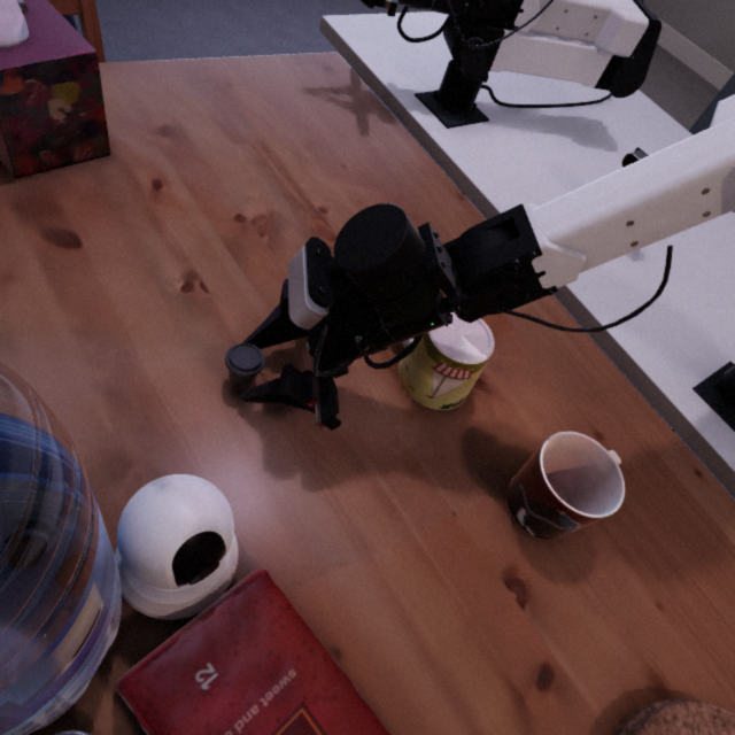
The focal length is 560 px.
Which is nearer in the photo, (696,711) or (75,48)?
(696,711)

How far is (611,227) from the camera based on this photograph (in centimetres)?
40.1

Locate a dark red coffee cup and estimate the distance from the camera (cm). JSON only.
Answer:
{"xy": [575, 474], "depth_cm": 54.8}

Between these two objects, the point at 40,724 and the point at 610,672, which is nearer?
the point at 40,724

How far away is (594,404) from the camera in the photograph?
655 millimetres

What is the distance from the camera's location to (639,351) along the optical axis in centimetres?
70.2

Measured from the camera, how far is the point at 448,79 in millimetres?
879

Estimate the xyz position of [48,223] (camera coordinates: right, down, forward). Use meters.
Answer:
(-0.338, -0.153, 0.599)

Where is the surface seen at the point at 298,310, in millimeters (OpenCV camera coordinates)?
(-51, -42, 417)

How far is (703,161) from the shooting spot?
1.223 feet

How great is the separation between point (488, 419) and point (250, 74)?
641mm

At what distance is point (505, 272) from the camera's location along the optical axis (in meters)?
0.422

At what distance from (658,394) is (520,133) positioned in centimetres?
50.1

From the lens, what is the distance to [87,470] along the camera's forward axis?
465 millimetres

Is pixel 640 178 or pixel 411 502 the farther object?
pixel 411 502

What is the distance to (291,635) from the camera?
1.299 feet

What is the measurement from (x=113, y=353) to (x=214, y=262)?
157mm

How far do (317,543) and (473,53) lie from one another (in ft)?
2.363
